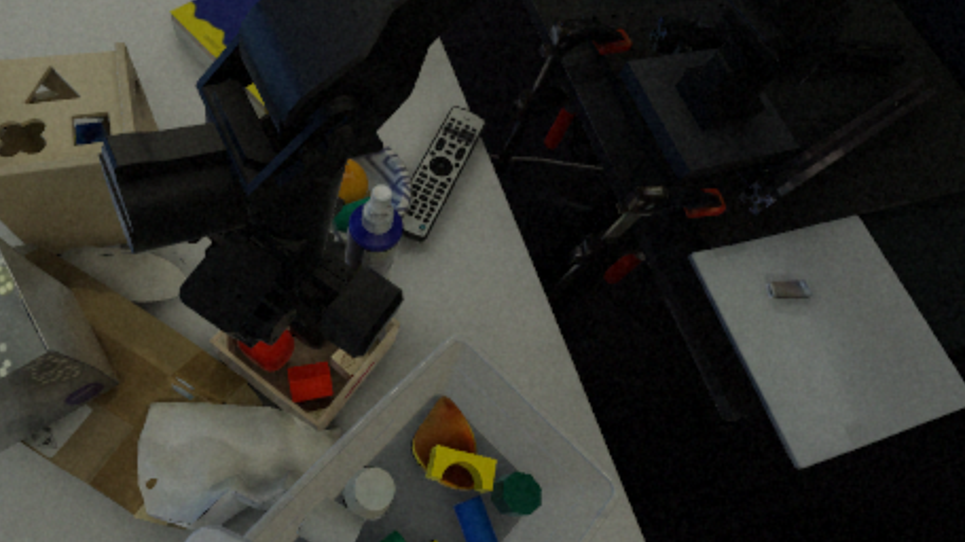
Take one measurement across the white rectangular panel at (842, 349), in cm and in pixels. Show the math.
Actual span: about 20.6 cm
Opposite edges: (784, 232), (886, 437)
Span in the image = sqrt((886 - 784)^2 + (437 - 232)^2) = 229 px
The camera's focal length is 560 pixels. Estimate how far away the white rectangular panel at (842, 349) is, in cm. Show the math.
Distance = focal length * actual span / span in the image = 560 * 20.6 / 229 = 50.4 cm
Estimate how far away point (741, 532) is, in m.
1.363
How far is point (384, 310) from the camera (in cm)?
40.4
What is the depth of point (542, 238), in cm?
160.1
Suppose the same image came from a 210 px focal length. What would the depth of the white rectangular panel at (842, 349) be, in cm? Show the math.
Distance = focal length * actual span / span in the image = 210 * 20.6 / 229 = 18.9 cm
